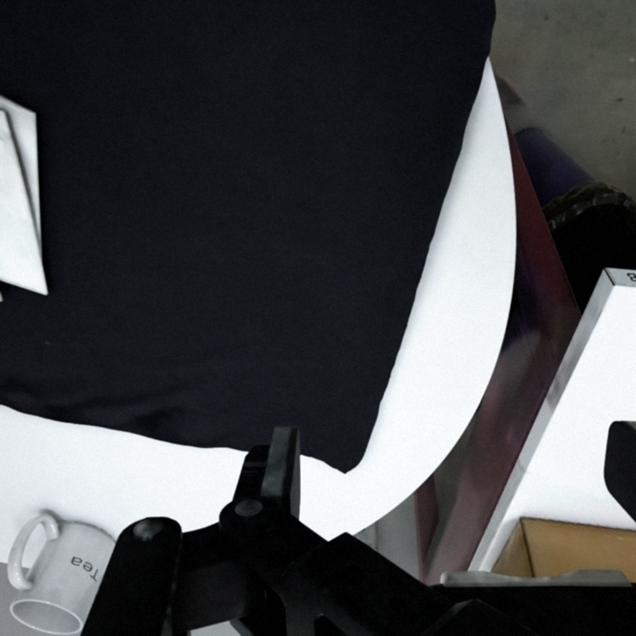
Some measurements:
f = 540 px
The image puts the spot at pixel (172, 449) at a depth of 55.8 centimetres.
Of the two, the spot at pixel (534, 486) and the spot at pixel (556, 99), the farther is the spot at pixel (556, 99).
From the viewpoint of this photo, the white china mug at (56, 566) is 61.2 centimetres away.
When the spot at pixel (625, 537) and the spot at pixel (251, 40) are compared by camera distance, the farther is the spot at pixel (625, 537).
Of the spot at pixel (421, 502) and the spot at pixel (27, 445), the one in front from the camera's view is the spot at pixel (27, 445).
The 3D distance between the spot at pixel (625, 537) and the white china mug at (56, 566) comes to 61.3 centimetres.
